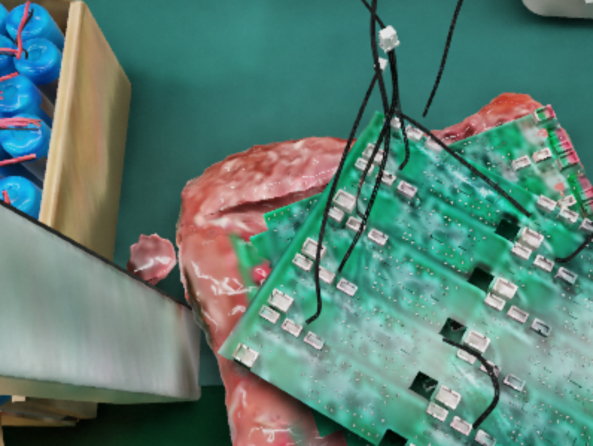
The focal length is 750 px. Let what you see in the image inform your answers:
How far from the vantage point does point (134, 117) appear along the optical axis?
1.285 feet

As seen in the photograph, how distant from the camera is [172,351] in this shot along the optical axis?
1.010 ft

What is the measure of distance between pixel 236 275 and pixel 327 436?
0.073 meters

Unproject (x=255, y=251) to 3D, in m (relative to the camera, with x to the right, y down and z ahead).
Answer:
(-0.016, 0.012, 0.318)

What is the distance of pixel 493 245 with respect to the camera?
0.292 metres

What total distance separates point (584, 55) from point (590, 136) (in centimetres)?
4.6

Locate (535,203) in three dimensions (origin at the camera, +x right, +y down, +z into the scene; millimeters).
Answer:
(98, -8, 297)

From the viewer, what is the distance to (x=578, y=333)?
0.911 ft

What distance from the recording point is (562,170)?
31.2 cm

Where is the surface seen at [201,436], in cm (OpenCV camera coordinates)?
(-4.1, 9.5, 34.5)

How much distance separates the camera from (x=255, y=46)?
0.397 m

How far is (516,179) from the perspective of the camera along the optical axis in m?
0.313

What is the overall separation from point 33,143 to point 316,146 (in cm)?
11.4

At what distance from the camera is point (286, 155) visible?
0.335m

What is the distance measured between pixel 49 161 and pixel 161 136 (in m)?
0.083

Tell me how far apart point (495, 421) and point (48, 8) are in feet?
0.846

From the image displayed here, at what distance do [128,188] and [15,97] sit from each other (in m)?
0.074

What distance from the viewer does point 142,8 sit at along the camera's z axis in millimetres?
412
